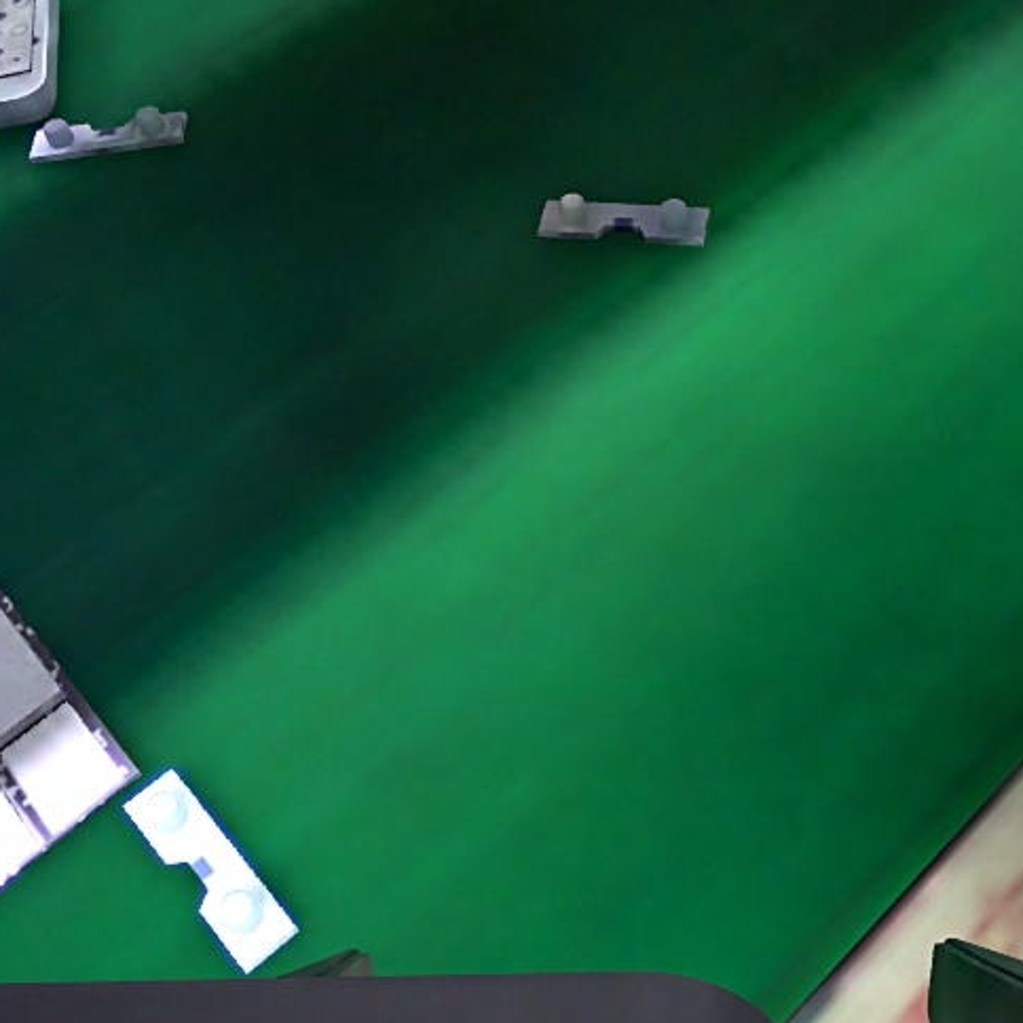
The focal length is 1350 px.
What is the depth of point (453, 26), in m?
0.387
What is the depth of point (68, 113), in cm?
37.8
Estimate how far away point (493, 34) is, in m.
0.383
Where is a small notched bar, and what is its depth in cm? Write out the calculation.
Pixel: (673, 225)
Endpoints: (541, 216), (708, 223)
Size in the image = √((708 − 541)² + (223 − 216)²) = 167 px
True size ≈ 4.1 cm
Depth = focal length × true size ÷ size in the image = 1350 × 4.1 ÷ 167 = 33.1 cm
